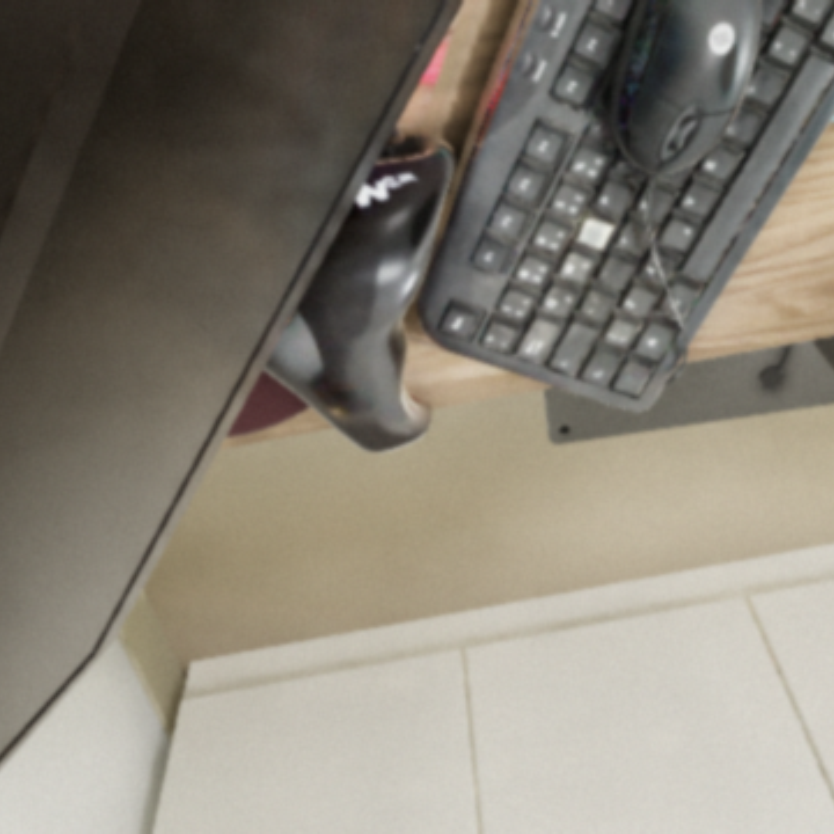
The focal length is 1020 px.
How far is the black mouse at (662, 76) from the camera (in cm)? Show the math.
Physical size ≈ 5.4 cm
Edges: (618, 65), (743, 96)
Apparent size = √((743 − 618)² + (96 − 65)²) = 129 px
Depth = focal length × physical size ÷ apparent size = 1020 × 5.4 ÷ 129 = 42.7 cm
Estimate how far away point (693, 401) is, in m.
1.17
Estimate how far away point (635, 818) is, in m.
1.30
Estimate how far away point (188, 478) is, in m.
0.45
